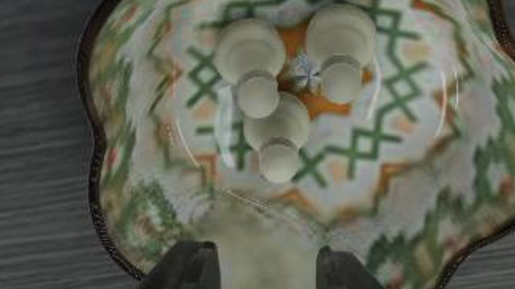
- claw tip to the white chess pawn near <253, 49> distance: 54 millimetres
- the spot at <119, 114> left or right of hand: left
